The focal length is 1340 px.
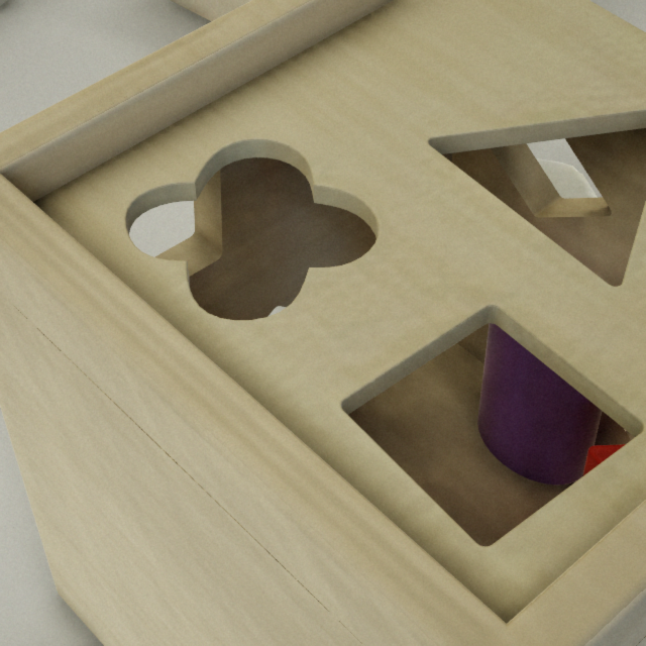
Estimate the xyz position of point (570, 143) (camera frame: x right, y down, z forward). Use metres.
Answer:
(0.056, -0.040, 0.301)

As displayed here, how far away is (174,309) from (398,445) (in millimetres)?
144

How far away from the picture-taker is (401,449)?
359 millimetres

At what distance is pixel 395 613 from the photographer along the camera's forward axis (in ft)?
0.58

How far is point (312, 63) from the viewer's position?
27.3 centimetres

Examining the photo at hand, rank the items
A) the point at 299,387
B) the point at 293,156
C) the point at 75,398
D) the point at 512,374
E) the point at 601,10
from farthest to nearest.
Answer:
1. the point at 512,374
2. the point at 601,10
3. the point at 293,156
4. the point at 75,398
5. the point at 299,387

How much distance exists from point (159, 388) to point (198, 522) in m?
0.03

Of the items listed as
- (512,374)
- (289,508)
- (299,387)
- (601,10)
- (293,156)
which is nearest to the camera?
(289,508)

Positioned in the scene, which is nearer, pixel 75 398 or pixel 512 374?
pixel 75 398

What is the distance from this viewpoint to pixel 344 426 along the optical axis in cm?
21.1

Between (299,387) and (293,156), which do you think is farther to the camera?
(293,156)

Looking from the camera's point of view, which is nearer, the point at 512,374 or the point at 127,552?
the point at 127,552

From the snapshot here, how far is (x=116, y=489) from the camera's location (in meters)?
0.25

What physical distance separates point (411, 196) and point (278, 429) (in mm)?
67

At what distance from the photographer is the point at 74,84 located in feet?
1.57

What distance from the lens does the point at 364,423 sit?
365mm

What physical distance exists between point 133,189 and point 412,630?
10.8 cm

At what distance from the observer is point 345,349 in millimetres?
222

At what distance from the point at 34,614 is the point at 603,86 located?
189 mm

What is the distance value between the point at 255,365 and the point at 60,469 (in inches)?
2.80

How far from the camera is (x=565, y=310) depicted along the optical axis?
0.23 metres

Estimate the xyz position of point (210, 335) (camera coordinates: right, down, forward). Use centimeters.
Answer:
(-1.9, 0.2, 22.4)

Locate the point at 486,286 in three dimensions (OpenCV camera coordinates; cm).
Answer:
(2.8, -0.6, 23.1)
